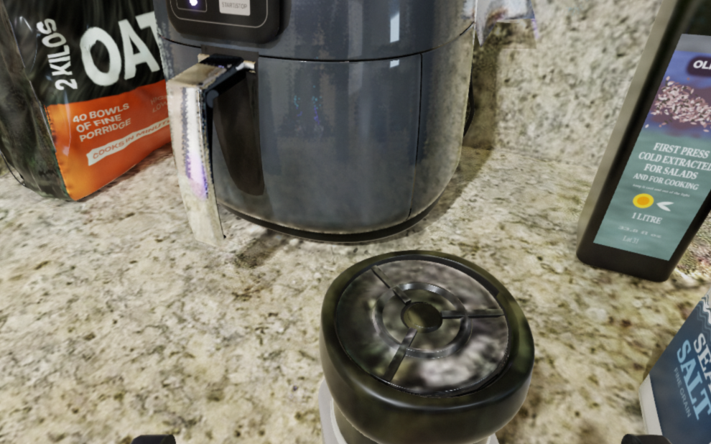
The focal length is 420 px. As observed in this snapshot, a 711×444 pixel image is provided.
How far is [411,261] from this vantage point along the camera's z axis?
11.8 cm

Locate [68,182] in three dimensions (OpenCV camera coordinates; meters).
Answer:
(-0.294, -0.040, 0.431)

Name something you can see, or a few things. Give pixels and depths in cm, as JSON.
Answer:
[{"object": "air fryer", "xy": [317, 149], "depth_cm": 30.3}]

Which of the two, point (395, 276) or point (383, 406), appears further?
point (395, 276)

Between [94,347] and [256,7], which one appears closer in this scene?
[256,7]

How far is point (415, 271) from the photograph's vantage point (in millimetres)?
115

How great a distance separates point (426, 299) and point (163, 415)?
0.23 m

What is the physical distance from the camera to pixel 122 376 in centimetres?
28.2

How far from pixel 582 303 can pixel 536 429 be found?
0.405 ft

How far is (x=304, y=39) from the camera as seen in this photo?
26.7 centimetres

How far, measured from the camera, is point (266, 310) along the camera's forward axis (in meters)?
0.33

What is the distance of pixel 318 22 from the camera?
0.26 meters

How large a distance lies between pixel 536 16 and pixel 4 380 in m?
0.56

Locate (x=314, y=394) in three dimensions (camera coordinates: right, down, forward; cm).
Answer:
(-2.6, 11.2, 27.0)

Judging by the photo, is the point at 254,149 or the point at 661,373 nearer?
the point at 661,373

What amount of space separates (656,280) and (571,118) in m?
0.22

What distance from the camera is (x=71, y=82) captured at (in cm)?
41.0

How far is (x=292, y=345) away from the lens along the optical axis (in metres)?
0.30
